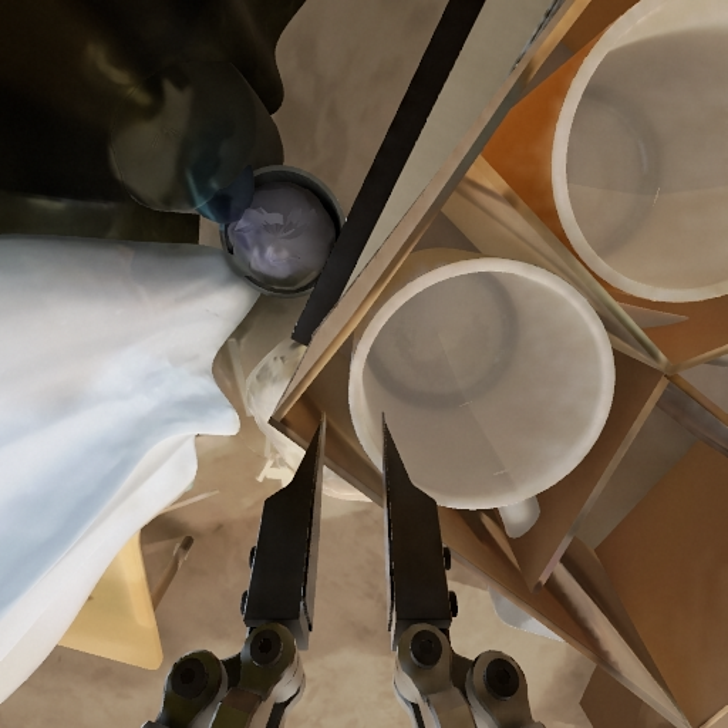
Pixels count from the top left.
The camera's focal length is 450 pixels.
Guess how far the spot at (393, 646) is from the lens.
3.9 inches.

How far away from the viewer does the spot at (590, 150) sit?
8.1 inches.

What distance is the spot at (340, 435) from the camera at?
6.4 inches.

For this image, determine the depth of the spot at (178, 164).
25.7 inches.

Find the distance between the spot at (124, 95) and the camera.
24.6 inches.

